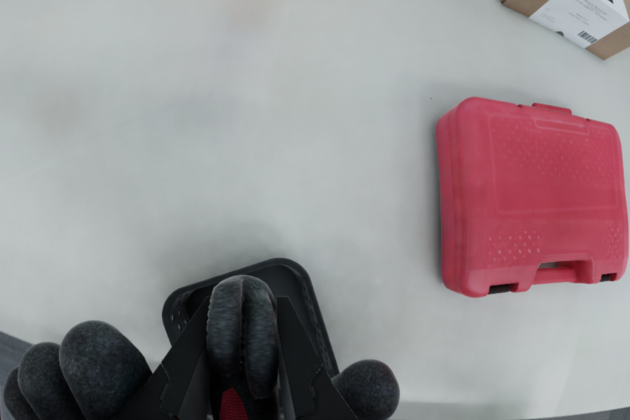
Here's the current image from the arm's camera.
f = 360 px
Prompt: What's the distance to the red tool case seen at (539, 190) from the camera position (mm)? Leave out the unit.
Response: 305

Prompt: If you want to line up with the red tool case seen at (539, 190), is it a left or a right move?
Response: right

